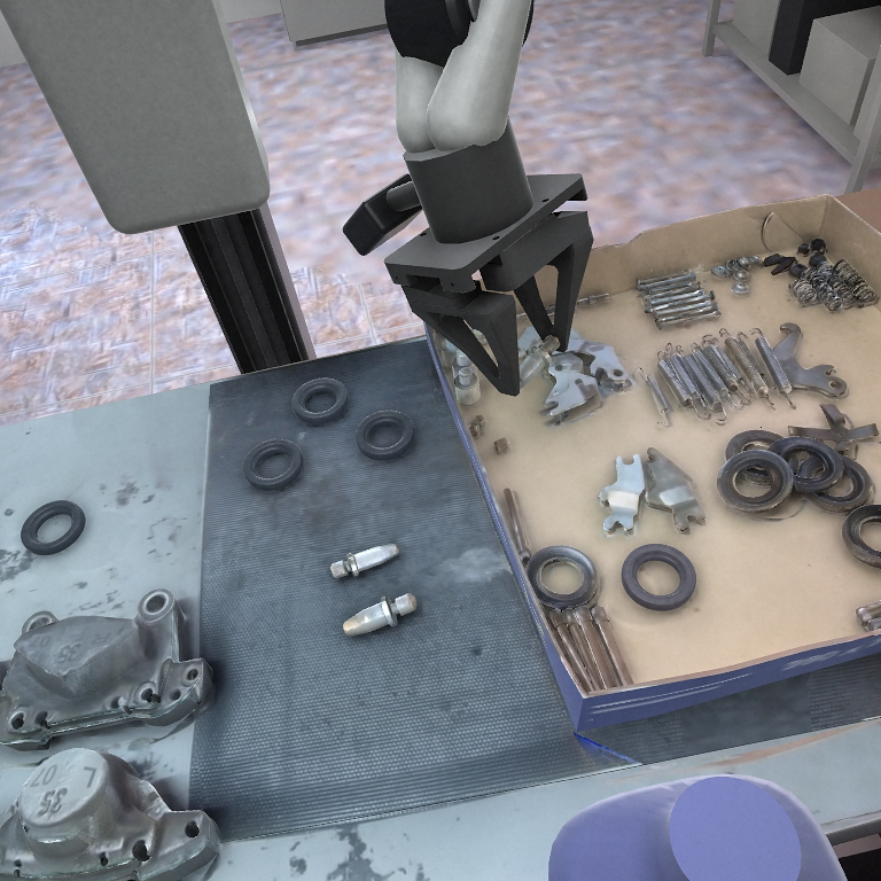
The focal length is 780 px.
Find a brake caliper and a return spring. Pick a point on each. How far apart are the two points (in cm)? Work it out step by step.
Brake caliper: pixel (71, 692), depth ≈ 44.0 cm
Return spring: pixel (769, 353), depth ≈ 57.9 cm
Difference in the image plane ≈ 50.0 cm
Depth difference = 57.9 − 44.0 = 13.9 cm
Straight-line distance = √(difference in the image plane² + depth difference²) = √(50.0² + 13.9²) = 51.9 cm
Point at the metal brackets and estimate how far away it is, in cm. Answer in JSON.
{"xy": [679, 498], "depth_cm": 50.8}
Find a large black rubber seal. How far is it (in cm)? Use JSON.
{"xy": [855, 545], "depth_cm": 46.9}
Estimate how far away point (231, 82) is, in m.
0.708
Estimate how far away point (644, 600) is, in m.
0.463
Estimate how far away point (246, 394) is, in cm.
63.2
